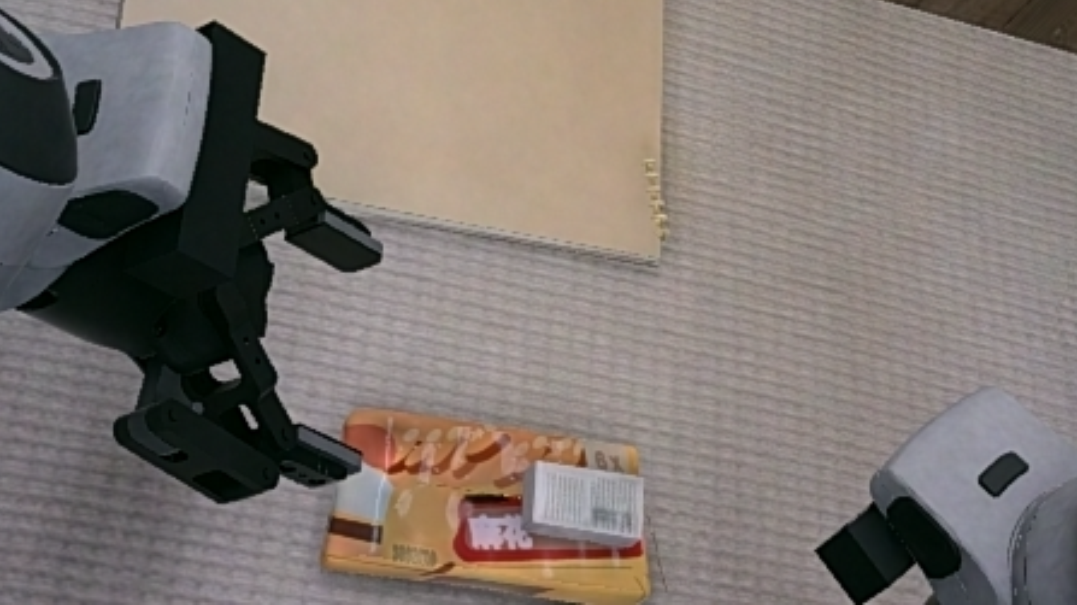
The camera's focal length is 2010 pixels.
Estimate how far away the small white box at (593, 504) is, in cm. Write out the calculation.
Physical size ≈ 5.7 cm
Endpoints: (523, 495), (643, 512)
Size in the image = sqrt((643 - 523)^2 + (512 - 495)^2) = 121 px
Depth = focal length * physical size / size in the image = 2010 * 5.7 / 121 = 94.7 cm
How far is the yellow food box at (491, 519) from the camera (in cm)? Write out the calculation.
Physical size ≈ 7.5 cm
Endpoints: (482, 587), (504, 427)
Size in the image = sqrt((504 - 482)^2 + (587 - 427)^2) = 162 px
Depth = focal length * physical size / size in the image = 2010 * 7.5 / 162 = 93.1 cm
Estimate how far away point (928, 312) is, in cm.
112.5
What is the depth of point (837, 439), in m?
1.055
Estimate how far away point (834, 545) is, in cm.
70.8
